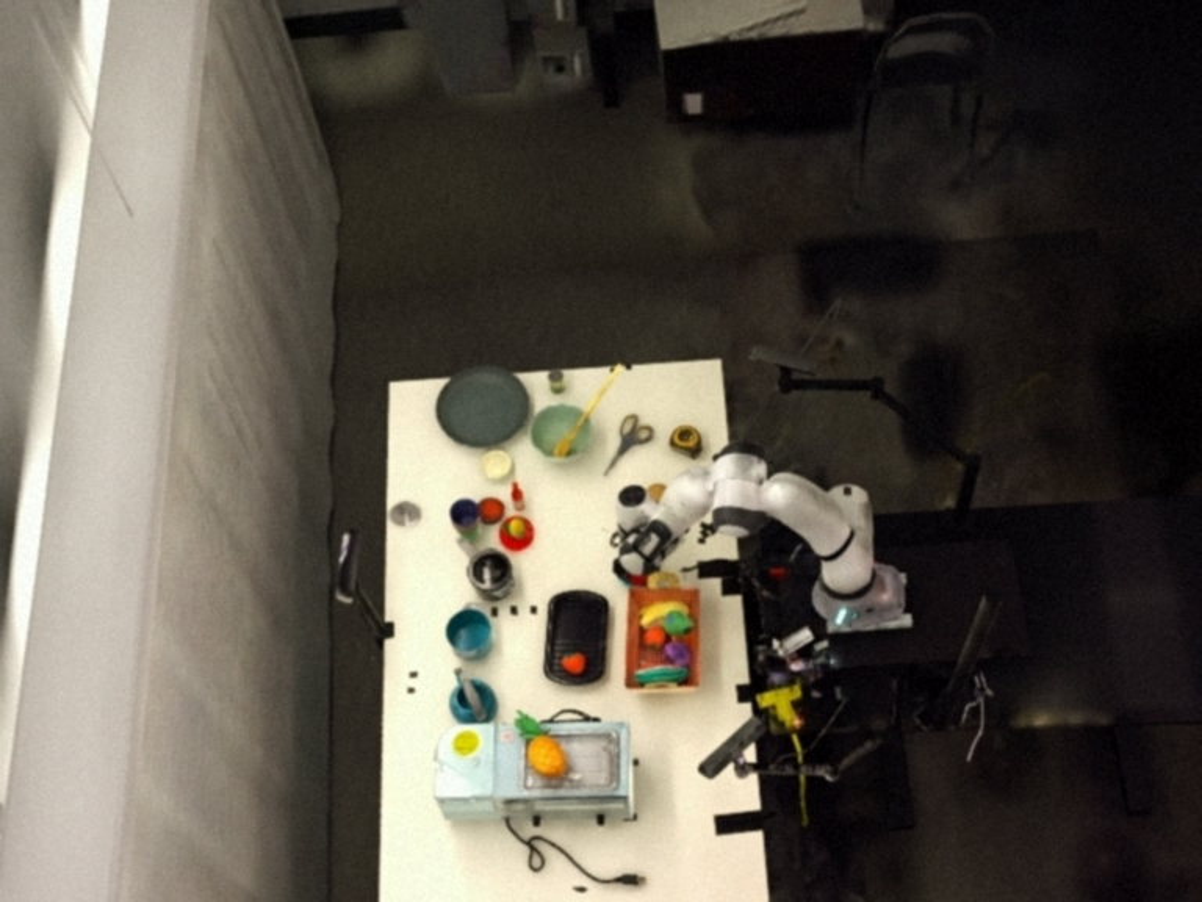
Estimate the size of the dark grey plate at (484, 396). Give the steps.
Actual span: about 25.5 cm
Edge pixels: (435, 407), (528, 407)
Span in the image = 528 - 435 = 93 px
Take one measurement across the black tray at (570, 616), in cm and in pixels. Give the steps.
Actual span: about 15.3 cm
Edge pixels: (546, 635), (606, 640)
Span in the image = sqrt((606 - 546)^2 + (640 - 635)^2) = 60 px
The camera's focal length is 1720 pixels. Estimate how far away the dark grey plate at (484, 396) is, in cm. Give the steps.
Distance from the camera = focal length * actual span / span in the image = 1720 * 25.5 / 93 = 471.6 cm
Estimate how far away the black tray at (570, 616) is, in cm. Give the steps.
Distance from the camera = focal length * actual span / span in the image = 1720 * 15.3 / 60 = 438.6 cm
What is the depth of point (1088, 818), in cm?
481.4
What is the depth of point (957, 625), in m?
4.233
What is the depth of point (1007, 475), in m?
5.356
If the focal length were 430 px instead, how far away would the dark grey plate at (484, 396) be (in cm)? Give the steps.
Distance from the camera = focal length * actual span / span in the image = 430 * 25.5 / 93 = 117.9 cm
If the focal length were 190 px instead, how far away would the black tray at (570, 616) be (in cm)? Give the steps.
Distance from the camera = focal length * actual span / span in the image = 190 * 15.3 / 60 = 48.5 cm
